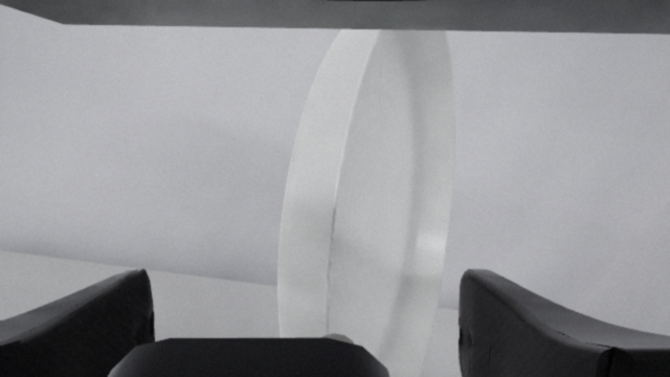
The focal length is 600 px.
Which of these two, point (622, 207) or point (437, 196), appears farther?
point (622, 207)

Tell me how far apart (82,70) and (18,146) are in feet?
0.25

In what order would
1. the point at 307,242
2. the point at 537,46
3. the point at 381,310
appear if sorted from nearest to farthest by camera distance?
1. the point at 307,242
2. the point at 381,310
3. the point at 537,46

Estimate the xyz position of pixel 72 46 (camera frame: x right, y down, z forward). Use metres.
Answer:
(-0.182, -0.098, 0.419)

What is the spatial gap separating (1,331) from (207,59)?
0.39 meters

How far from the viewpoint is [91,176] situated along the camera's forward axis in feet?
1.57

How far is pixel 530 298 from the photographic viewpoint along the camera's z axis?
0.11 meters

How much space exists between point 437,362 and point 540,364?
585 mm

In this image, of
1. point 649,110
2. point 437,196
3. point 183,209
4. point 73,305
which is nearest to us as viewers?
point 73,305

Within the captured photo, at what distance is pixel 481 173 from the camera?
2.096ft

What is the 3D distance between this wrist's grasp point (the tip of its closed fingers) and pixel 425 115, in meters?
0.20

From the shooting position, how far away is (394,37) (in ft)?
0.86

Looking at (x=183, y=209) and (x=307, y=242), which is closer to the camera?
(x=307, y=242)

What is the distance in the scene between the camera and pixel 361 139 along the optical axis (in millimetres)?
235

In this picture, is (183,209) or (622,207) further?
(622,207)

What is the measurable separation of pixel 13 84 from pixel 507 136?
17.70 inches

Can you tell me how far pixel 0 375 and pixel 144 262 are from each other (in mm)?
488

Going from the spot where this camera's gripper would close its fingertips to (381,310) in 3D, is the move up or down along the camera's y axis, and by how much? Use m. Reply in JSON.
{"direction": "down", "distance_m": 0.031}

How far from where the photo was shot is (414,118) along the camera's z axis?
0.31 metres

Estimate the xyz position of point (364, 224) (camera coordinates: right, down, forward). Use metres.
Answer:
(0.012, 0.015, 0.249)

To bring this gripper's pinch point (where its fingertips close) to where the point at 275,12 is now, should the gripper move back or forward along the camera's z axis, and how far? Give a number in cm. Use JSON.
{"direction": "back", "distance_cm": 11.7}

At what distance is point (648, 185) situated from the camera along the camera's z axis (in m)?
0.76

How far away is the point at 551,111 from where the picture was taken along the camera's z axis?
2.048ft

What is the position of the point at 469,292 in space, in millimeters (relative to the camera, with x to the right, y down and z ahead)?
(27, 21, 122)

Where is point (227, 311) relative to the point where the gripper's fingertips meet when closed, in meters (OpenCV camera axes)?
(-0.092, 0.085, 0.417)

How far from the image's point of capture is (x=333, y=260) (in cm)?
21.9

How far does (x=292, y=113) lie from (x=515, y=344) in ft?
1.41
